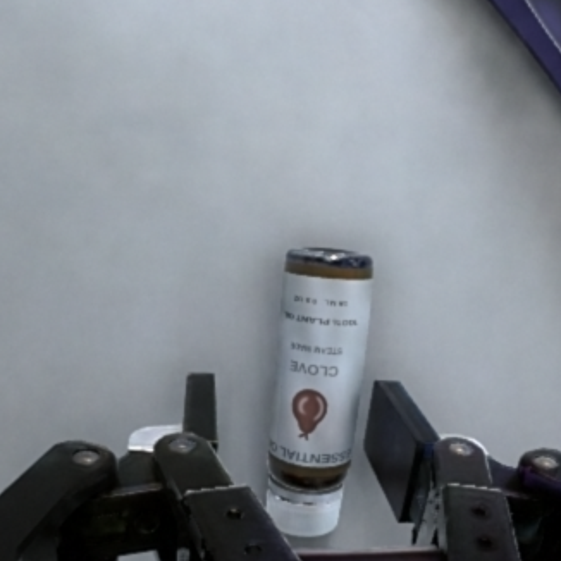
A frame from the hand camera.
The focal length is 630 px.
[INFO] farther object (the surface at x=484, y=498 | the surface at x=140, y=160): the surface at x=140, y=160
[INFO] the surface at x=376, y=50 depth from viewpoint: 6.8 inches
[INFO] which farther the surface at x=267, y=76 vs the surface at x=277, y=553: the surface at x=267, y=76
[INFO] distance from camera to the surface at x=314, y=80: 6.8 inches
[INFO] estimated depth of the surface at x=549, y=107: 7.1 inches
